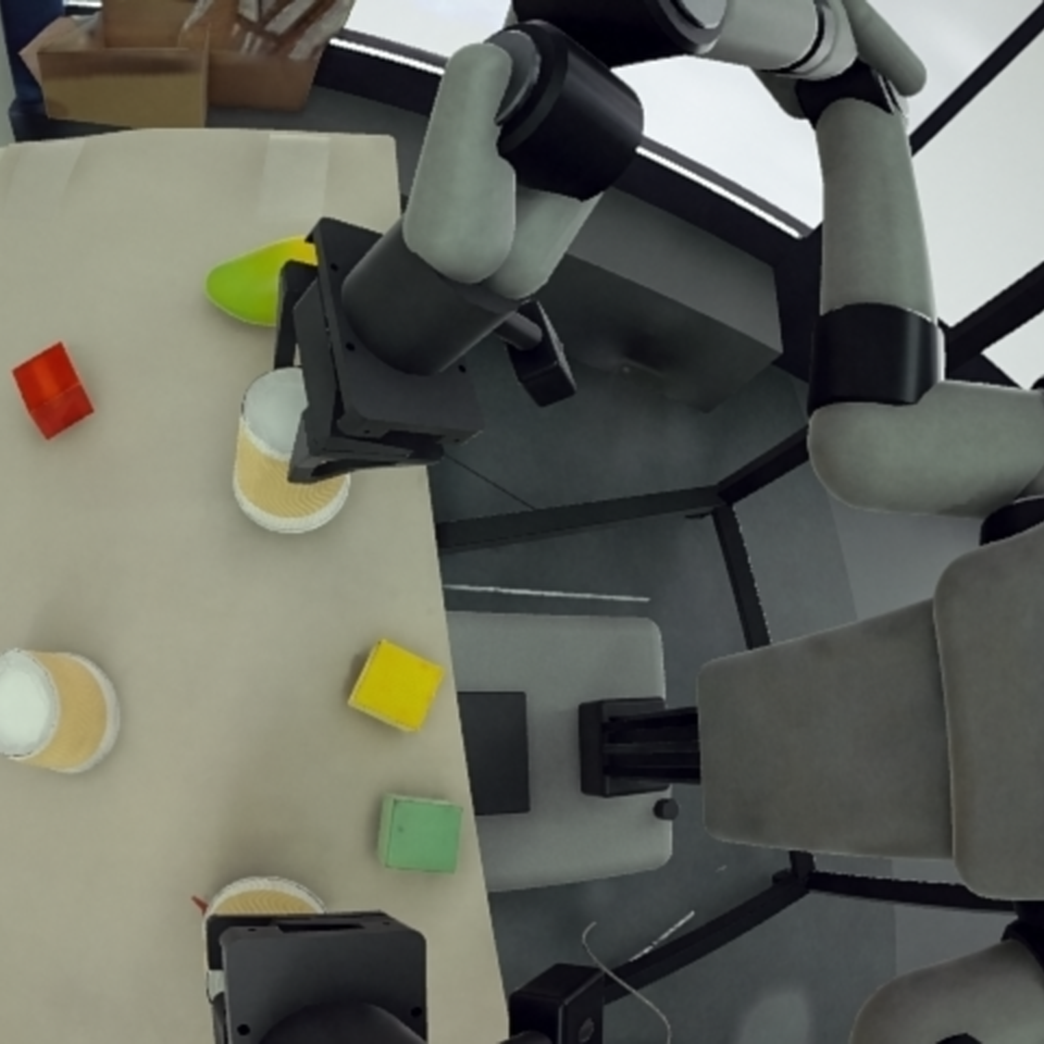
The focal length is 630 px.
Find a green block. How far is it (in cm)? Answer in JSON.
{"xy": [407, 838], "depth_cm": 30.9}
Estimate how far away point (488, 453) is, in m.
1.352
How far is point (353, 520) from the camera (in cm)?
39.8
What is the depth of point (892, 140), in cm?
30.2
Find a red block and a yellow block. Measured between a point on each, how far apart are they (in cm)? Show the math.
Red block: at (57, 381), depth ≈ 32.2 cm
Yellow block: at (377, 692), depth ≈ 33.1 cm
Difference across the image ≈ 27.5 cm
Depth difference = 33.1 - 32.2 = 0.9 cm
Total distance = √(difference across the image² + depth difference²) = √(27.5² + 0.9²) = 27.5 cm
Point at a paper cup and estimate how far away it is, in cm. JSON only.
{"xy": [51, 697], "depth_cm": 23.8}
